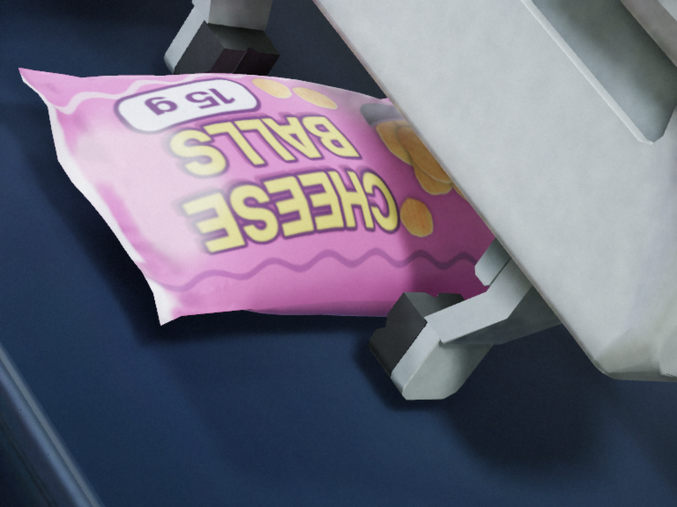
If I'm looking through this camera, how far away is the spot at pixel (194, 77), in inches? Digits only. 22.0
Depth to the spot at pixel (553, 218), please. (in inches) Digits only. 19.8
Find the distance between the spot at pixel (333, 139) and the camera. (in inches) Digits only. 21.9
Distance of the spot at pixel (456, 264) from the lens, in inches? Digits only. 22.2
